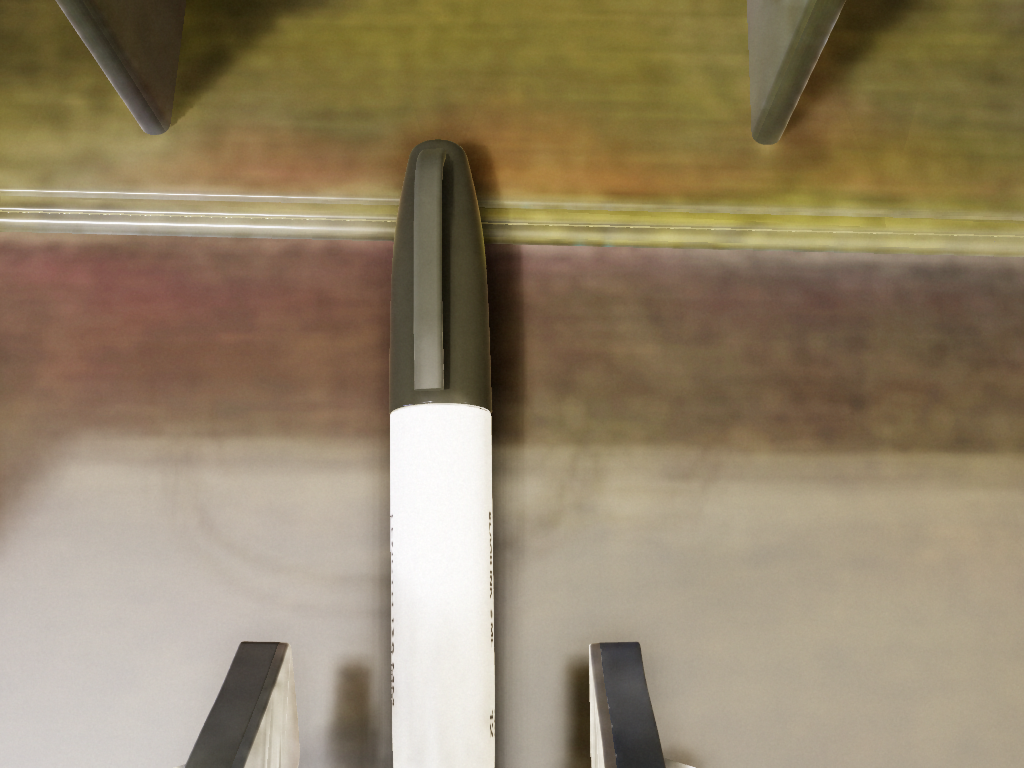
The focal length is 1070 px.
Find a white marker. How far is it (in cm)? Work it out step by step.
Position in the image: (443, 452)
Endpoints: (391, 586), (492, 585)
Span in pixels = √((492 − 391)² + (586 − 585)²) = 101 px
Actual span ≈ 1.7 cm
Depth = focal length × actual span ÷ span in pixels = 1070 × 1.7 ÷ 101 = 18.0 cm
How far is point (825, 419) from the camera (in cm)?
20.3
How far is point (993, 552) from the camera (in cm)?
19.6
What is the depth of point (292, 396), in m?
0.205
